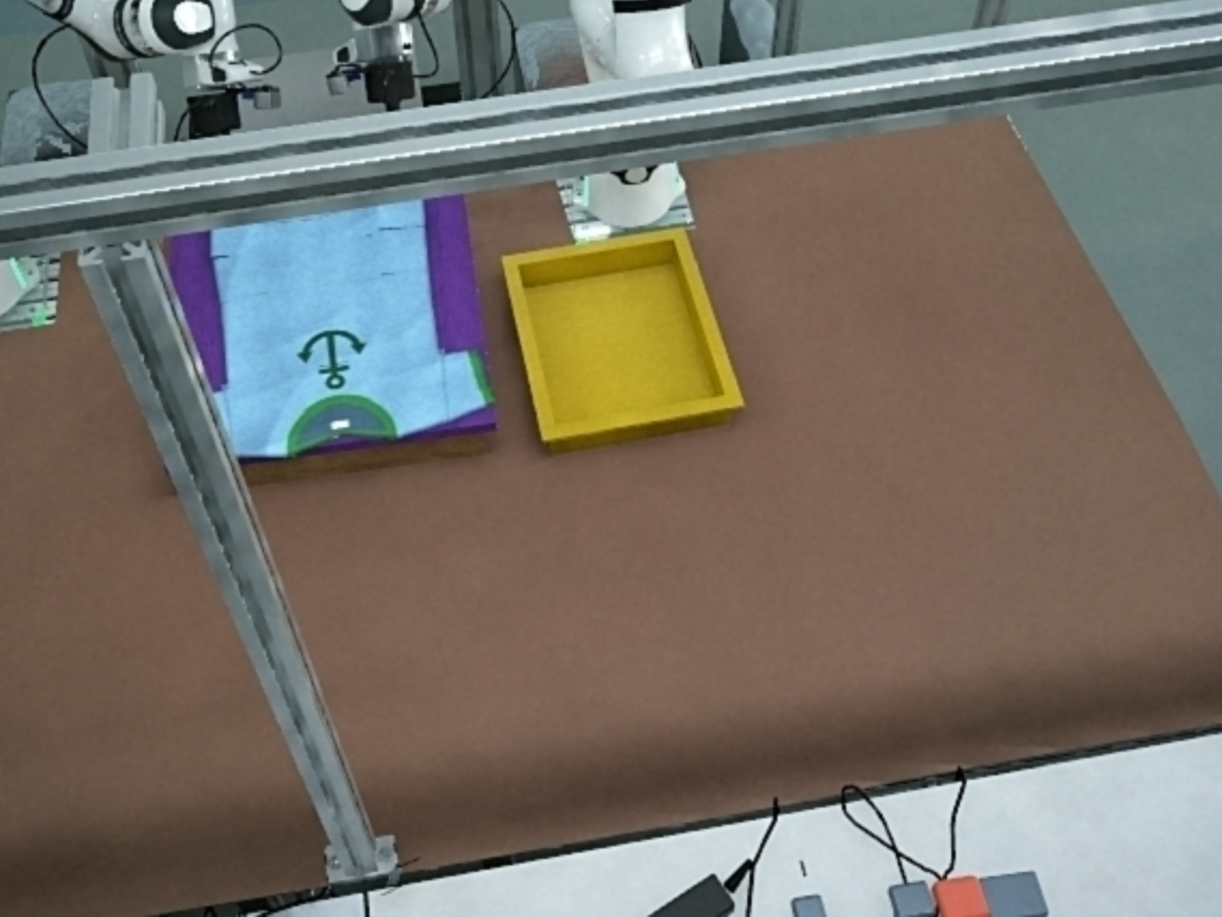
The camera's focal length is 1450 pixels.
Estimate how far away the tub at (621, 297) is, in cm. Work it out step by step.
Actual span: about 28.8 cm
Opposite edges: (524, 356), (715, 322)
Apparent span = sqrt((715 - 524)^2 + (356 - 322)^2) = 194 px
Depth = focal length * actual span / apparent span = 1450 * 28.8 / 194 = 215.3 cm
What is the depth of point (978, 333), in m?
2.18
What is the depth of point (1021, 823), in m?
1.73
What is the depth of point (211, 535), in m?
1.10
